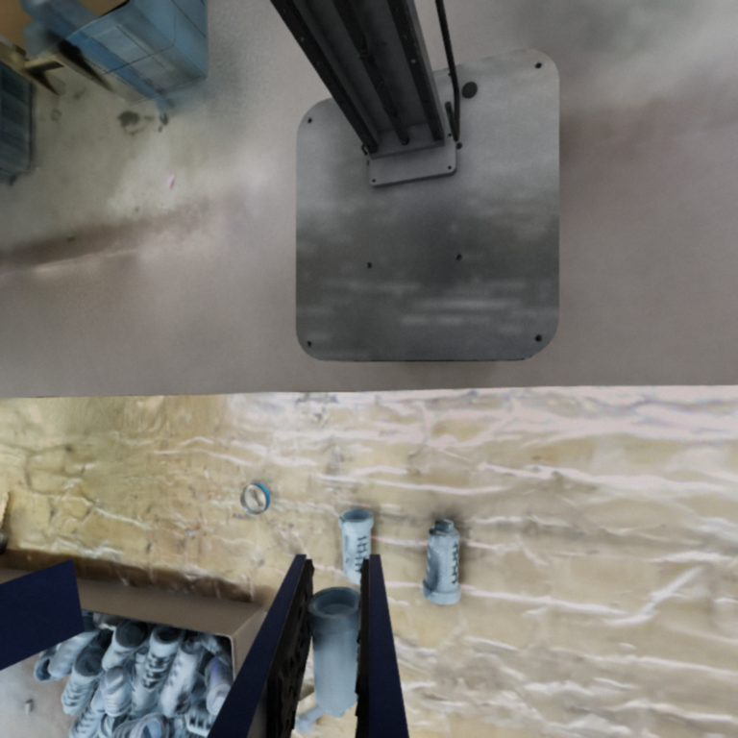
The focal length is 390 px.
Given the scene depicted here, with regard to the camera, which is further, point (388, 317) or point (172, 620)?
point (388, 317)

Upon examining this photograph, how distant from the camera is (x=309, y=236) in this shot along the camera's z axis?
836mm

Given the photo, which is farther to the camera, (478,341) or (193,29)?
(193,29)

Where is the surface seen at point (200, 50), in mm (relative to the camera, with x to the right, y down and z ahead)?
(-587, -1109, 1363)

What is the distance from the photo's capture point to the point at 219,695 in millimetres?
193

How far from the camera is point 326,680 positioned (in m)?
0.117

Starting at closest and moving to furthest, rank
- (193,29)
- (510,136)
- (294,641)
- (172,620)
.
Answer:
(294,641)
(172,620)
(510,136)
(193,29)

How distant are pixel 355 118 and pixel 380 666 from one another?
71.7 cm

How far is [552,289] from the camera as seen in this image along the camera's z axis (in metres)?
0.676

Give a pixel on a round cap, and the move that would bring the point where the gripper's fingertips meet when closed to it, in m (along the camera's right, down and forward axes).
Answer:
(250, 494), offset (-0.058, -0.003, 0.096)

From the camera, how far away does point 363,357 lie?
793 millimetres

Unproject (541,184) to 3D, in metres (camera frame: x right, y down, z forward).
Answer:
(0.300, -0.322, 0.682)

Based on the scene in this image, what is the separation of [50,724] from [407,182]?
0.837m

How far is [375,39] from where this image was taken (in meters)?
0.521

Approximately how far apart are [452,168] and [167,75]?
127.3cm

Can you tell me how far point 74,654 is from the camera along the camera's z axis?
23.4 centimetres

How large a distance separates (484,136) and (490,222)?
0.158m

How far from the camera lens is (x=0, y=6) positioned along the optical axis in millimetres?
1069
